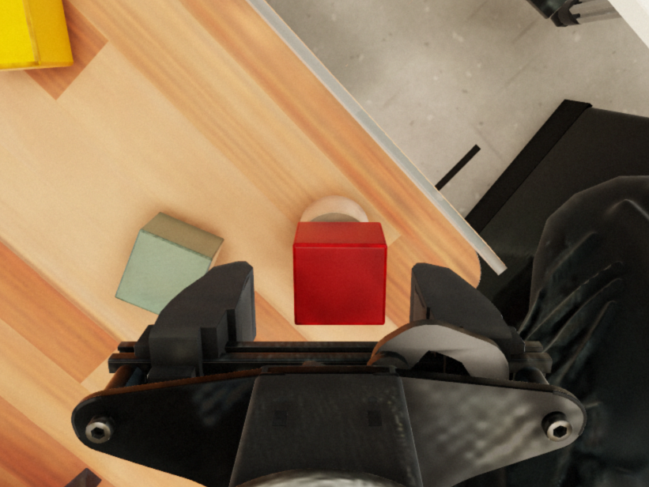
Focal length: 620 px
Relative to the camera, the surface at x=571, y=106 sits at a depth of 73.0 cm.
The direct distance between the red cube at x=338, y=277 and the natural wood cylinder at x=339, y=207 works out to 3.9 cm.
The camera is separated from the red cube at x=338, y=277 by 20.2 cm.
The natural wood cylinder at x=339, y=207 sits 23.2 cm from the camera.
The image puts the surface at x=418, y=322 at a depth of 12.7 cm.
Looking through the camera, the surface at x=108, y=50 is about 23.9 cm away.
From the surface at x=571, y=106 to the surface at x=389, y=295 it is 56.4 cm.
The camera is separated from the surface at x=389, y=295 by 26.6 cm.
